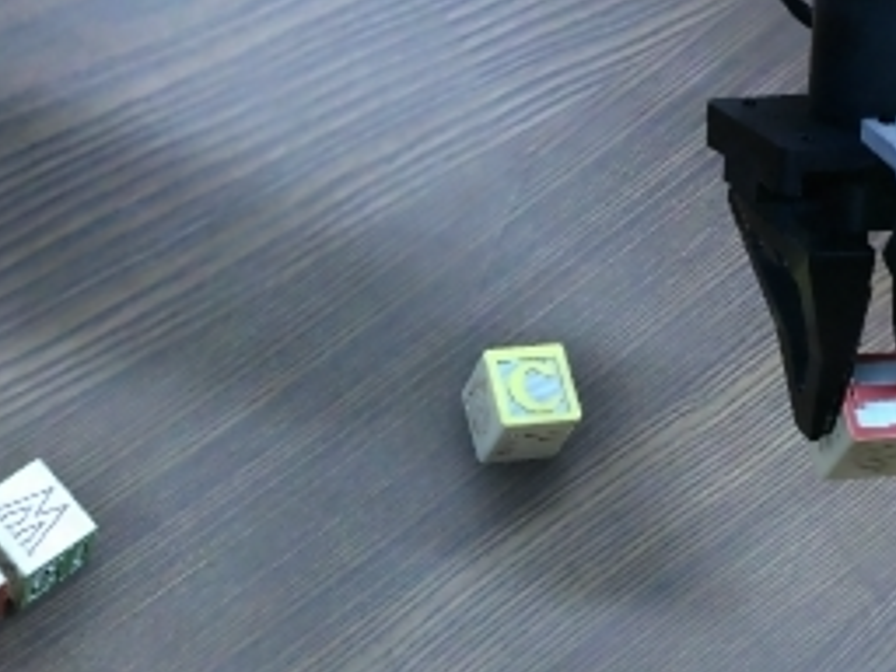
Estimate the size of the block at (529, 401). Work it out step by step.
Physical span ≈ 4.0 cm
Edge pixels: (466, 408), (576, 397)
Apparent span = √((576 - 466)² + (408 - 397)²) = 111 px
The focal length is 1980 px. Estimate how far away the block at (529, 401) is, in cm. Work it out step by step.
Depth = focal length · physical span / apparent span = 1980 · 4.0 / 111 = 71.4 cm
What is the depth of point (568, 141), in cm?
76.5
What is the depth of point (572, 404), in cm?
68.1
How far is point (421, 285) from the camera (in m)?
0.725
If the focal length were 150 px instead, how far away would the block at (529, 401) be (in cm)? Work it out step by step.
Depth = focal length · physical span / apparent span = 150 · 4.0 / 111 = 5.4 cm
